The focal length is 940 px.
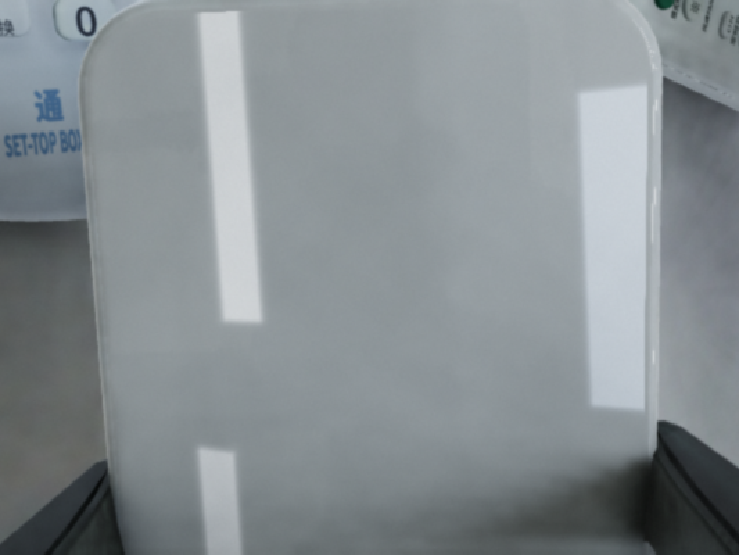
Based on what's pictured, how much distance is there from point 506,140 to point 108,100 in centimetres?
3.6

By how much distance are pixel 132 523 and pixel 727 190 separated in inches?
9.52

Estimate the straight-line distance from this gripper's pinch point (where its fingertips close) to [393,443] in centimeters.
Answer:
1.3

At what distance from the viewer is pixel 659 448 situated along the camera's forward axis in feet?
0.299

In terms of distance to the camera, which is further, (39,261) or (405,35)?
(39,261)

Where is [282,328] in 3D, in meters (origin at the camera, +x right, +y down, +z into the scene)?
(-0.008, 0.005, 0.088)

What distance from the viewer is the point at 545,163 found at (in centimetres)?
8.6

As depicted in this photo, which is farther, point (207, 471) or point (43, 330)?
point (43, 330)

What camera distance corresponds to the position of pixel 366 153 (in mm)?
86

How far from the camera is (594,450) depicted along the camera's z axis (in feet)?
0.296

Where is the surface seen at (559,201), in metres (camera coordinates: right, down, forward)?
(0.017, -0.007, 0.086)

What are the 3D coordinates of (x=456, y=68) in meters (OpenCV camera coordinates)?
(0.008, -0.019, 0.084)

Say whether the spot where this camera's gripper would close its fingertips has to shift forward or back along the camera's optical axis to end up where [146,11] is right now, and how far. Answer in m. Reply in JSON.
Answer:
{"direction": "back", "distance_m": 0.017}

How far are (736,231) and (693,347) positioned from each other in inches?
1.55

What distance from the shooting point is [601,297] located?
0.088 metres

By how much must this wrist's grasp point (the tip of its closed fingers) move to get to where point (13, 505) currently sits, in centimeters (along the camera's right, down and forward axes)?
(-6.7, 1.9, 7.3)

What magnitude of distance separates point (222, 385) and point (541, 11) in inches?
1.78

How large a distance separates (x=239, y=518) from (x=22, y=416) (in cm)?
9.6

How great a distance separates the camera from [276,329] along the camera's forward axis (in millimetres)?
88

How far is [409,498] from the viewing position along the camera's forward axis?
0.298 feet

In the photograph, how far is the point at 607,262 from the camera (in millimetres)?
87

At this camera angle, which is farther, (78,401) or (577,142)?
(78,401)

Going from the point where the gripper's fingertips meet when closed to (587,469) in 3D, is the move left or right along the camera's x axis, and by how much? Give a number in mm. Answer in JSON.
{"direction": "right", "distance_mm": 20}

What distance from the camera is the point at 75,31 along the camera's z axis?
14.6 centimetres

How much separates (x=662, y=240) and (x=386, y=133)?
20.5 centimetres
